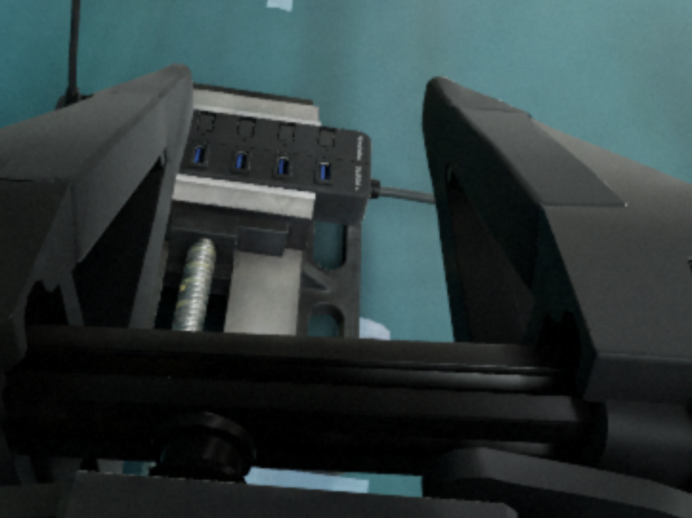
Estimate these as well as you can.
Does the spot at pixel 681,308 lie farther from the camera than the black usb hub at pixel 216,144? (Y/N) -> N.
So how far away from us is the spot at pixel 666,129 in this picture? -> 58.4 cm.
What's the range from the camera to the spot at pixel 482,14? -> 63.1 cm or so.
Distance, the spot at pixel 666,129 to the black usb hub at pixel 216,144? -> The distance is about 31.7 cm.
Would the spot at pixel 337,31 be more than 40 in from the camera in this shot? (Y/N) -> N.
